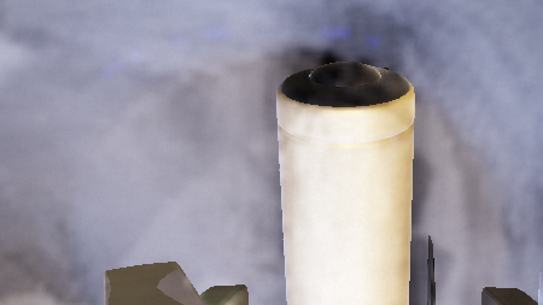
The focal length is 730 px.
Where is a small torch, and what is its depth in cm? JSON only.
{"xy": [371, 180], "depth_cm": 12.0}
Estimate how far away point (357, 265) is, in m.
0.126
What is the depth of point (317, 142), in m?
0.117
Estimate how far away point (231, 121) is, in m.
0.140
